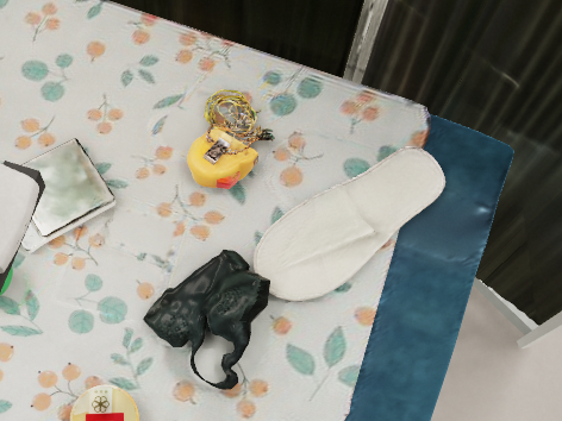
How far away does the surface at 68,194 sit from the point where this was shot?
99.4 cm
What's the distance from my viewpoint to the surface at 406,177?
105.8 cm
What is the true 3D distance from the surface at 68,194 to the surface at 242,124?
23.6 cm
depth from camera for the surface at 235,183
102.2 cm
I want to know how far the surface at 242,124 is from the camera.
106.5 cm
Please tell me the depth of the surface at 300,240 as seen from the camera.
100.6 cm
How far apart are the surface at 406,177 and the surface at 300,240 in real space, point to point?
16.1 cm
